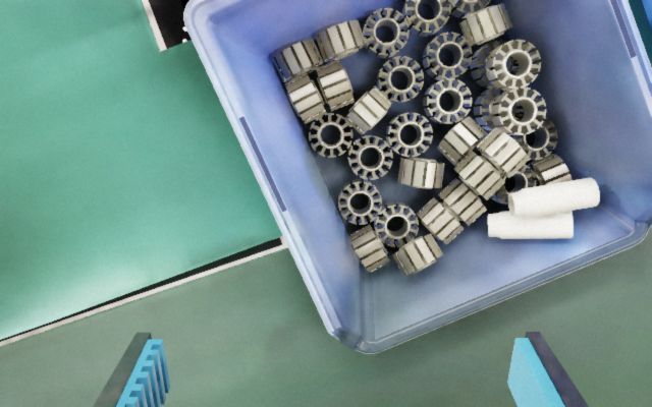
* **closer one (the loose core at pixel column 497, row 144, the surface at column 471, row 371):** The loose core at pixel column 497, row 144
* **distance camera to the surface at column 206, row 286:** 23.4 centimetres
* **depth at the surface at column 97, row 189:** 22.8 centimetres
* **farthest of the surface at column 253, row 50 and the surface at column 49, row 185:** The surface at column 49, row 185
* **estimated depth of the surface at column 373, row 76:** 21.8 centimetres
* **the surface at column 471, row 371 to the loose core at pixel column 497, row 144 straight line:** 10.5 centimetres
